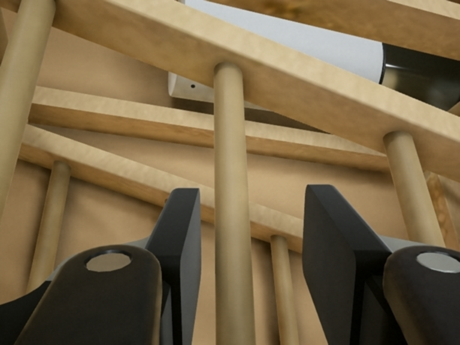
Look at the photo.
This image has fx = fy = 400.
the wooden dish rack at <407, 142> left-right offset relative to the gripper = Right by 4.8 cm.
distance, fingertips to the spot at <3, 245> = 13.5 cm.
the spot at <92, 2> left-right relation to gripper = Left.
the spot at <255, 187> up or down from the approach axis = Down.
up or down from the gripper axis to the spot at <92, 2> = Up.
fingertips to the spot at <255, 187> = 13.5 cm.
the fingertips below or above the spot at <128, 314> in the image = Above.
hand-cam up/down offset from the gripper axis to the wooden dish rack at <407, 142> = Up by 1.4 cm.
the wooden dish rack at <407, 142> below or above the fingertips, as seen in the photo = Above.
